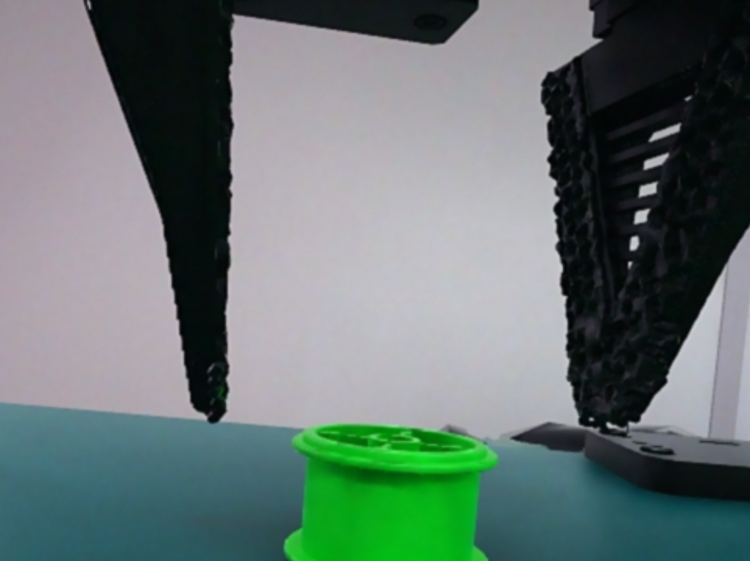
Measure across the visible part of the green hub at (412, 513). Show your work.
True span ~ 2.7 cm
Edge pixels: (304, 503), (475, 519)
Span in pixels = sqrt((475 - 304)**2 + (519 - 503)**2) = 172 px
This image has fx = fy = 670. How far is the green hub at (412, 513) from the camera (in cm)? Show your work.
Distance = focal length * true span / span in pixels = 670 * 2.7 / 172 = 10.5 cm
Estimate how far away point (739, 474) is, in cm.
19.1
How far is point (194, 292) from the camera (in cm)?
9.1
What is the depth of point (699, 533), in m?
0.153
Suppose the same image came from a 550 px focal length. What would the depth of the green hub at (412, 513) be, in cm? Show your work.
Distance = focal length * true span / span in pixels = 550 * 2.7 / 172 = 8.6 cm
